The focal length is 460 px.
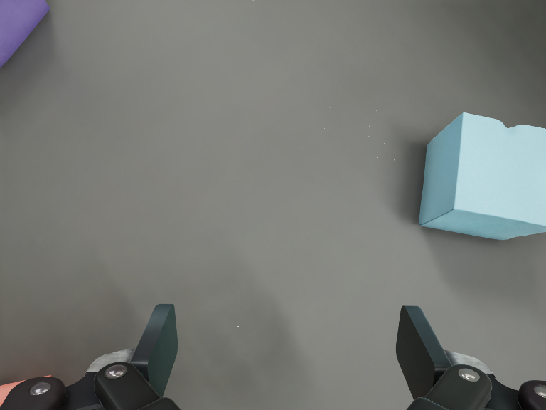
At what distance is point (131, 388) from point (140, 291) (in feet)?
0.598

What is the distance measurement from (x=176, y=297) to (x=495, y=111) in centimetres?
26.1

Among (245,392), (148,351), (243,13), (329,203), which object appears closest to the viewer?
(148,351)

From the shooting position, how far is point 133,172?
315mm

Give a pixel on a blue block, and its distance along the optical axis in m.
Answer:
(473,157), 0.265 m

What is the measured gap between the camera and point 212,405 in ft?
0.945

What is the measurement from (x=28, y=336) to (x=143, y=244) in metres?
0.090

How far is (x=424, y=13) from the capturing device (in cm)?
34.8

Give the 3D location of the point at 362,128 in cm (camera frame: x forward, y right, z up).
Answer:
(32.8, 6.4, 5.4)

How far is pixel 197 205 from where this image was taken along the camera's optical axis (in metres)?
0.312

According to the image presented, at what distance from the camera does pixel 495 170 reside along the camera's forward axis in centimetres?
26.4

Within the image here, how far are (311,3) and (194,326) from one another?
0.812 feet

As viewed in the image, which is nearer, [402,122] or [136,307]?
[136,307]

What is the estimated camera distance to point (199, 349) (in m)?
0.294

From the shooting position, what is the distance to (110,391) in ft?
0.403

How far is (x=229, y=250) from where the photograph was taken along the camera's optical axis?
30.7 cm

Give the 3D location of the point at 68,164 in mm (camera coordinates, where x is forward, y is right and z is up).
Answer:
(314, -139, 28)

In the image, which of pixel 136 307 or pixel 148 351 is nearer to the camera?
pixel 148 351
